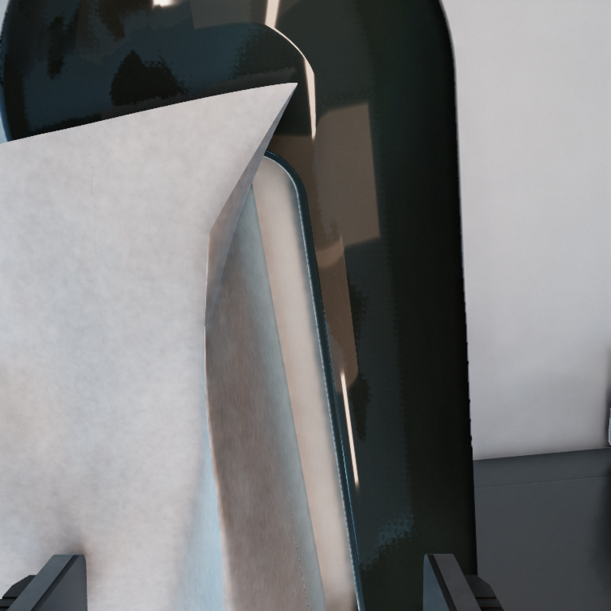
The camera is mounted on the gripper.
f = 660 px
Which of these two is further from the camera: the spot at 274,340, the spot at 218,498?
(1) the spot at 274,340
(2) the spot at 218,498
1
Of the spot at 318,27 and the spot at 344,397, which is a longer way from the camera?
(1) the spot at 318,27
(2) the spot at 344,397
2
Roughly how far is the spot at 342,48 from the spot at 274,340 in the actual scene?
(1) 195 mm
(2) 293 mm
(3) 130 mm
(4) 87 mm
4
